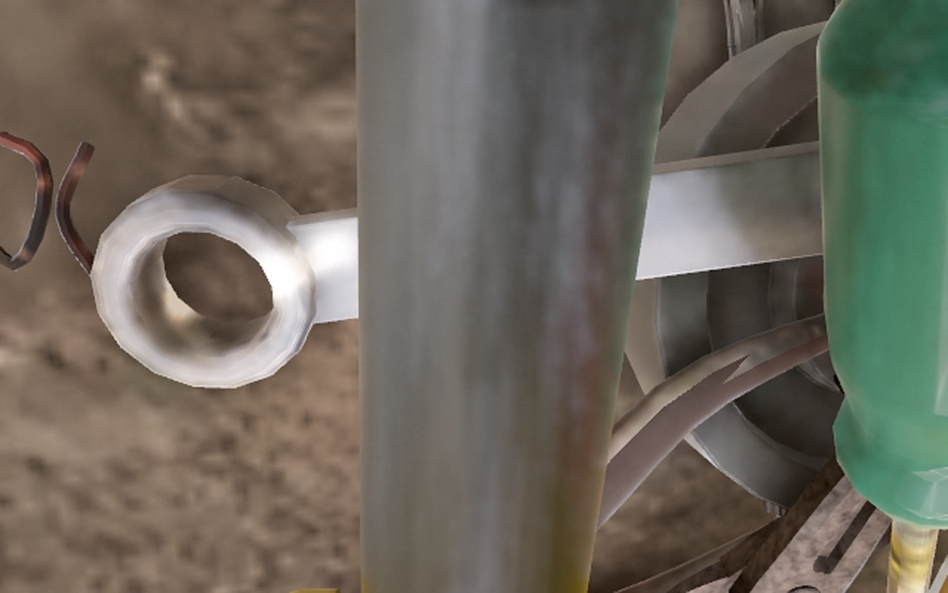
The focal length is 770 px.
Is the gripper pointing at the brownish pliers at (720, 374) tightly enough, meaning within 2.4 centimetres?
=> no
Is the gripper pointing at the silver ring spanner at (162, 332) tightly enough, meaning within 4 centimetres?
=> no
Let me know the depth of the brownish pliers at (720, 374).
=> about 16.2 centimetres
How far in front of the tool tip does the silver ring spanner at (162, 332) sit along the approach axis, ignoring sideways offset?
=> about 7.2 centimetres
